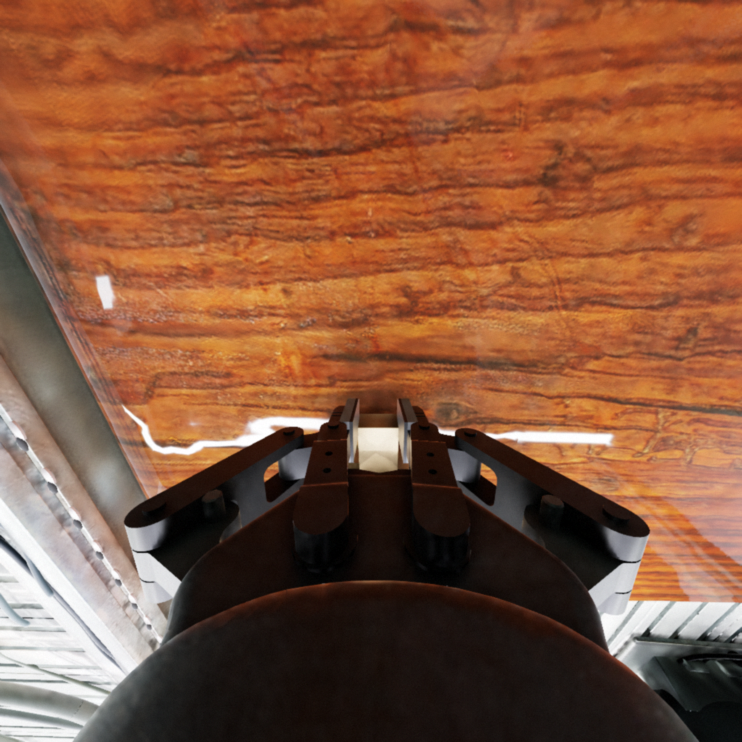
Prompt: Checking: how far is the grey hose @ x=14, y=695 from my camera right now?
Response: 0.231 m

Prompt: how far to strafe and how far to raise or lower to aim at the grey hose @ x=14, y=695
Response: left 0.333 m / down 0.281 m

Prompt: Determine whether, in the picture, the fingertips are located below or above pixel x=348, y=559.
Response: above

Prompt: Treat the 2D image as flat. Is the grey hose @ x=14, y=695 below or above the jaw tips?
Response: below

